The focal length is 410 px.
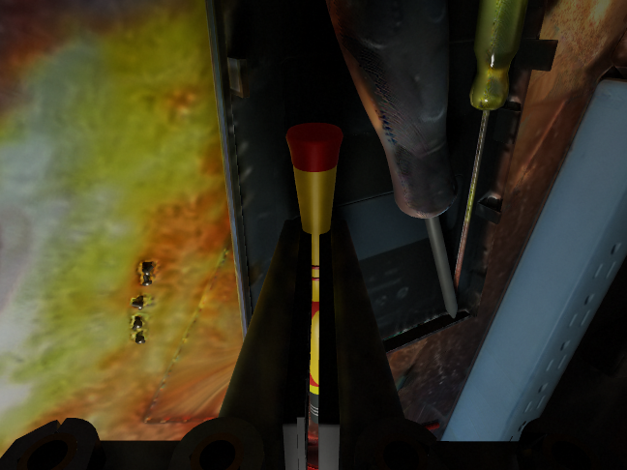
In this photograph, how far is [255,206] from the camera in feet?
0.419

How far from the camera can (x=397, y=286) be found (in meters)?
0.182

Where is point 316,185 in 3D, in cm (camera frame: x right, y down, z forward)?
(0.1, -1.2, 9.8)

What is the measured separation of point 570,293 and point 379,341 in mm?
179

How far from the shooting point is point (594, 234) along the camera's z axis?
0.195 metres

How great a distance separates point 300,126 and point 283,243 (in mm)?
28

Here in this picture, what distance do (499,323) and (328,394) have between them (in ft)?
0.676

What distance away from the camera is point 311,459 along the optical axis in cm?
19.7

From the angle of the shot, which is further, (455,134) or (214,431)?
(455,134)

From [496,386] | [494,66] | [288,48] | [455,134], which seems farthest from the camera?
[496,386]

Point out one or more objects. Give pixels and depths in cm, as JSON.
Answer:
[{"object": "long yellow-green screwdriver", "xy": [493, 57], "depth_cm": 13.8}]

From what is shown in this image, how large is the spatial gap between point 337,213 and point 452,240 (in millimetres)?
70

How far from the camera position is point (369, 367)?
6.5cm

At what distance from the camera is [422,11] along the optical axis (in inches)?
3.80

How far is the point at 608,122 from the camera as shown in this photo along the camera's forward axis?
19.1 centimetres

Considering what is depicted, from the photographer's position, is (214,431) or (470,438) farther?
(470,438)

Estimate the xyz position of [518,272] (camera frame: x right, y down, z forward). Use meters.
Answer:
(0.115, 0.021, 0.227)

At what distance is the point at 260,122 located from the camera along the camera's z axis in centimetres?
11.8
